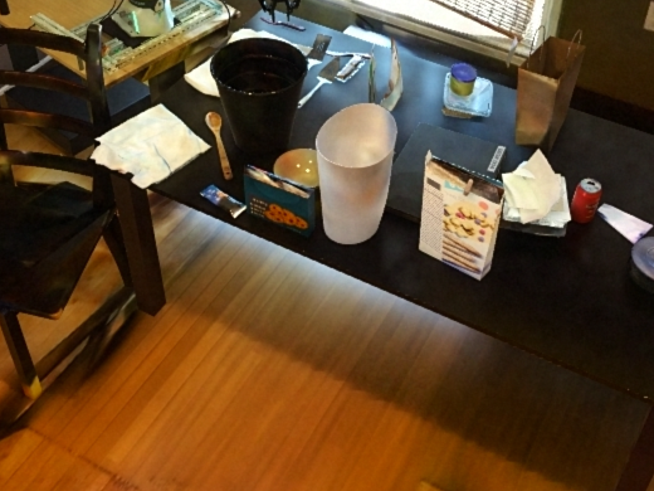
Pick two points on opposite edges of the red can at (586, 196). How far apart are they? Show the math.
Physical span ≈ 13.0 cm
Opposite edges: (578, 222), (592, 178)
Span in pixels = √((592 − 578)² + (222 − 178)²) = 46 px
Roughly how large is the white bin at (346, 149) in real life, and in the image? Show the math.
Physical span ≈ 36.7 cm
Opposite edges: (356, 104), (356, 242)
Span in pixels = 242 − 104 = 138 px
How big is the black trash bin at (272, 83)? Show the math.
Physical span ≈ 34.6 cm
Opposite edges: (259, 37), (259, 155)
Span in pixels = 155 − 37 = 118 px
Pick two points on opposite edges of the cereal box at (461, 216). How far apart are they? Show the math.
Physical span ≈ 19.7 cm
Opposite edges: (422, 209), (499, 223)
Span in pixels = √((499 − 422)² + (223 − 209)²) = 78 px
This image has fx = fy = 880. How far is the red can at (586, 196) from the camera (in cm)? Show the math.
Distance from the camera = focal length × physical span / span in pixels = 880 × 13.0 / 46 = 248.7 cm
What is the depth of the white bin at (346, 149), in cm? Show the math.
Distance from the camera = focal length × physical span / span in pixels = 880 × 36.7 / 138 = 234.0 cm
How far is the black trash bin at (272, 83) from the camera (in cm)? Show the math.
Distance from the camera = focal length × physical span / span in pixels = 880 × 34.6 / 118 = 258.0 cm
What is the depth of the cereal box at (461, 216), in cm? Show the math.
Distance from the camera = focal length × physical span / span in pixels = 880 × 19.7 / 78 = 222.3 cm
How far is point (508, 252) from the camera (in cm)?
234.0
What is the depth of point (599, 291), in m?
2.253
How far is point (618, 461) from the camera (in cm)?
271.5
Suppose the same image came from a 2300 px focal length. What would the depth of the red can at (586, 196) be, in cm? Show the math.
Distance from the camera = focal length × physical span / span in pixels = 2300 × 13.0 / 46 = 650.0 cm
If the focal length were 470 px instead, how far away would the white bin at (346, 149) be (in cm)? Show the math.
Distance from the camera = focal length × physical span / span in pixels = 470 × 36.7 / 138 = 125.0 cm
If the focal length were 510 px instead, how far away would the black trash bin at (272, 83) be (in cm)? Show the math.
Distance from the camera = focal length × physical span / span in pixels = 510 × 34.6 / 118 = 149.5 cm
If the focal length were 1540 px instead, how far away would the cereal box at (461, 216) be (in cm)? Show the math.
Distance from the camera = focal length × physical span / span in pixels = 1540 × 19.7 / 78 = 388.9 cm
